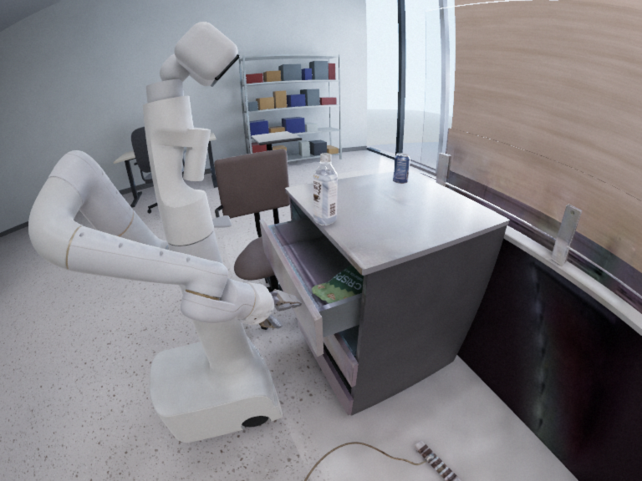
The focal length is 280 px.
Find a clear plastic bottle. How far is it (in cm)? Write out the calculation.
Pixel: (323, 187)
Edges: (325, 162), (325, 225)
Apparent span = 225 - 162 = 63 px
Actual span ≈ 18.1 cm
Depth = focal length * actual span / apparent span = 280 * 18.1 / 63 = 80.4 cm
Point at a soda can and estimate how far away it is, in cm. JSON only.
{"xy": [404, 164], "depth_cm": 107.2}
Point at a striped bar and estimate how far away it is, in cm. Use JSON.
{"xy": [433, 458], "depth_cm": 82.9}
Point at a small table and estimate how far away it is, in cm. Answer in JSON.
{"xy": [287, 135], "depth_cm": 165.2}
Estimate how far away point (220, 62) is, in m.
0.45
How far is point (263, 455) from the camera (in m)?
0.92
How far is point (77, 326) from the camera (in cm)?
144.8
